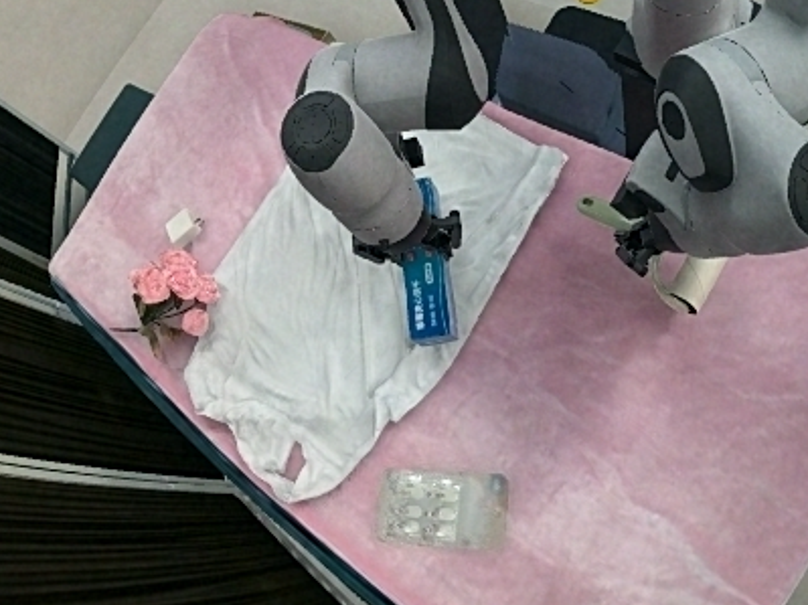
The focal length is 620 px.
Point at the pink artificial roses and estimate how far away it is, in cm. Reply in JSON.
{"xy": [175, 280], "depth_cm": 93.8}
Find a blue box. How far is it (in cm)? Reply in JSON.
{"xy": [426, 310], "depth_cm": 75.7}
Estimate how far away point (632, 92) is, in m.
0.864
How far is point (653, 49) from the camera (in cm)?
75.1
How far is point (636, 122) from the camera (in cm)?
93.6
